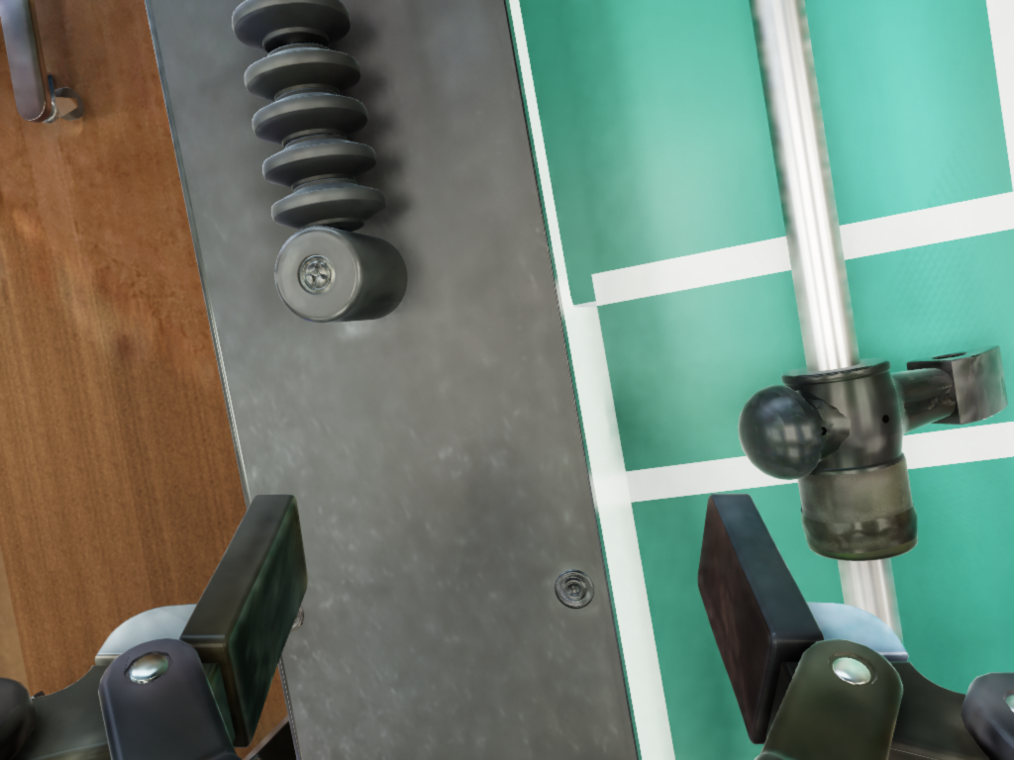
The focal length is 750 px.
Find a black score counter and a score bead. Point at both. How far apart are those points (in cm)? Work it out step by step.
Black score counter: pixel (321, 255), depth ≈ 19.9 cm
Score bead: pixel (325, 210), depth ≈ 19.9 cm
Gap across the image ≈ 1.2 cm
Depth gap = 19.9 - 19.9 = 0.0 cm
Total distance = √(gap across the image² + depth gap²) = √(1.2² + 0.0²) = 1.2 cm
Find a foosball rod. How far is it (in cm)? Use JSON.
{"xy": [858, 422], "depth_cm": 22.4}
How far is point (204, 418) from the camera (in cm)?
123.8
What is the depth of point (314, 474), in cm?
24.2
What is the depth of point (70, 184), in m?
1.260
